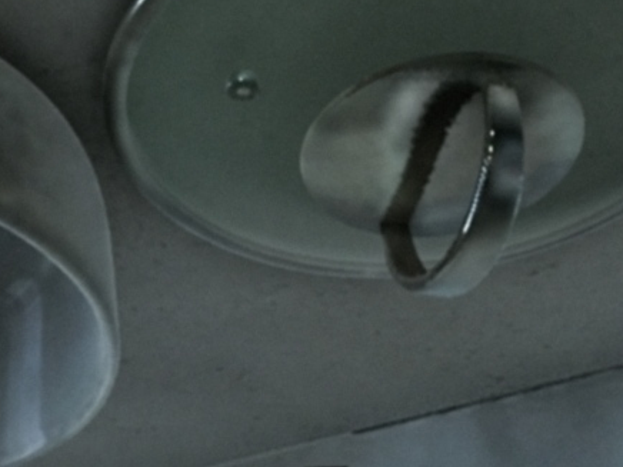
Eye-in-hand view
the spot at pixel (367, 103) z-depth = 0.341 metres.
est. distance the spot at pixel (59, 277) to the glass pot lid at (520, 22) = 0.164 metres.
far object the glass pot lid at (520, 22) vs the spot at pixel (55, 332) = The spot at pixel (55, 332).
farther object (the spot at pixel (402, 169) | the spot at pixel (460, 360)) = The spot at pixel (460, 360).
